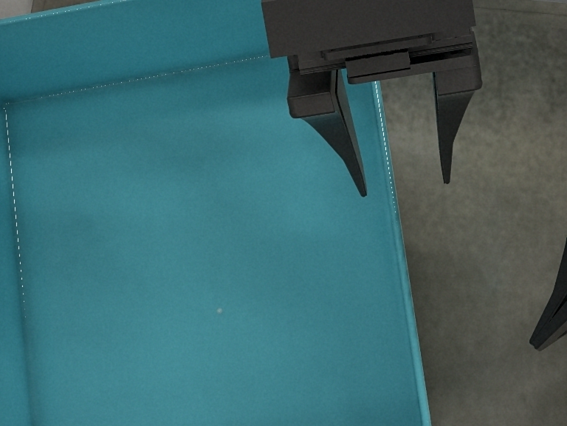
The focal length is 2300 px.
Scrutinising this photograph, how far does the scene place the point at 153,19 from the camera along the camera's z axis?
1.26 metres

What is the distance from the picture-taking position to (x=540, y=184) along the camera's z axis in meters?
1.27

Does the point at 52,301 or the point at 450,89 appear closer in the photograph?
the point at 450,89

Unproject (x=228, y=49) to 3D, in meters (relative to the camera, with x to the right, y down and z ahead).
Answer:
(-0.031, -0.093, 1.308)

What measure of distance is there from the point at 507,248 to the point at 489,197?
0.101 ft

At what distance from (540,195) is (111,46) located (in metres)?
0.25

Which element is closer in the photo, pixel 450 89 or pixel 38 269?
pixel 450 89

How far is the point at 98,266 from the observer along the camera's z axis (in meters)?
1.30

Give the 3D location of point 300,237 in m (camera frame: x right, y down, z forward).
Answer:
(0.009, 0.013, 1.286)

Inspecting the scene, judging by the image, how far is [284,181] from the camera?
1296mm

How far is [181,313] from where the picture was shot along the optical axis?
128.5 cm

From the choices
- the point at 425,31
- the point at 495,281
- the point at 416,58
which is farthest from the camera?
the point at 495,281

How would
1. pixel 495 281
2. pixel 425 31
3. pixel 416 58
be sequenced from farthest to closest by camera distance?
pixel 495 281
pixel 416 58
pixel 425 31

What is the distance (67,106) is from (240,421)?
0.703 feet

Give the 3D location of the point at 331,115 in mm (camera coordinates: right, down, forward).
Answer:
(23, -46, 1081)

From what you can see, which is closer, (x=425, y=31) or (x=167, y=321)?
(x=425, y=31)

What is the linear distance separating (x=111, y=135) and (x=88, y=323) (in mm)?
111

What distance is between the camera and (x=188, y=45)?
1.30 metres

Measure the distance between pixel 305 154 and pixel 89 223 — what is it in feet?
0.42

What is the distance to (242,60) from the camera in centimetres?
132.0

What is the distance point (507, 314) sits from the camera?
125.6cm

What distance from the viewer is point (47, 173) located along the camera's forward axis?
1322 millimetres
